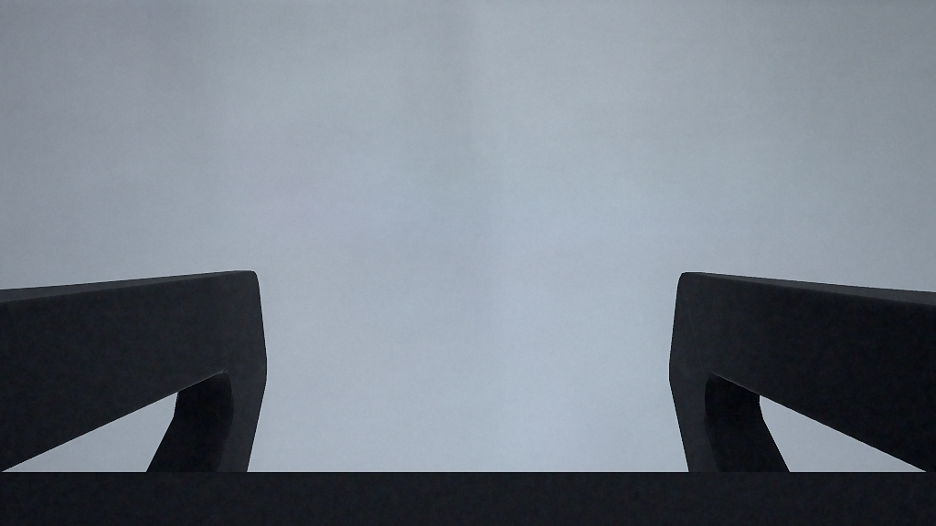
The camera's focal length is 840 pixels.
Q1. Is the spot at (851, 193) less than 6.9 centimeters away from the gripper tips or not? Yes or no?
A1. No

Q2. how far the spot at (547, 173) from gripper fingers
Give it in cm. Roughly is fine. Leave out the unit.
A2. 9

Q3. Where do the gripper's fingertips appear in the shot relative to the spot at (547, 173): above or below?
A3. Below

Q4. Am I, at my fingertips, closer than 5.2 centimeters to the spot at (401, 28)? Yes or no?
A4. No

